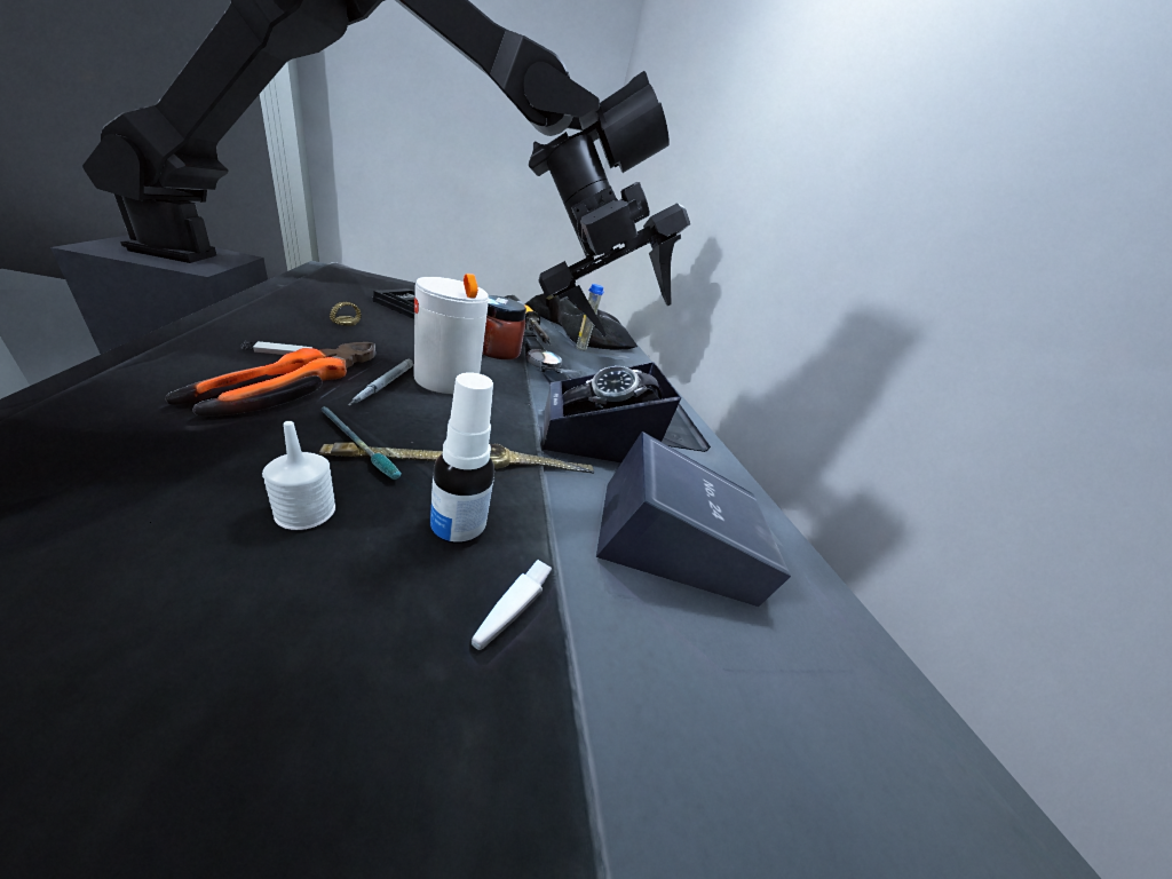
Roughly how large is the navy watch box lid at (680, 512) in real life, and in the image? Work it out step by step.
Physical size ≈ 12.6 cm
Edge pixels: (606, 490), (775, 542)
Size in the image = √((775 − 606)² + (542 − 490)²) = 177 px
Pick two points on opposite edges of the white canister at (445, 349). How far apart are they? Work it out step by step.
Physical size ≈ 9.2 cm
Edge pixels: (440, 392), (451, 298)
Size in the image = √((451 − 440)² + (392 − 298)²) = 95 px
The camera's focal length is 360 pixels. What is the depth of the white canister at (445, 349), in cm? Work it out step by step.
Distance = focal length × physical size / size in the image = 360 × 9.2 / 95 = 34.9 cm
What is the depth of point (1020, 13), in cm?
23.2
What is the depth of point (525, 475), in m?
0.295
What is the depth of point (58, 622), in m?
0.145
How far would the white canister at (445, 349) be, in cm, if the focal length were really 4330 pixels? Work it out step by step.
Distance = focal length × physical size / size in the image = 4330 × 9.2 / 95 = 419.3 cm
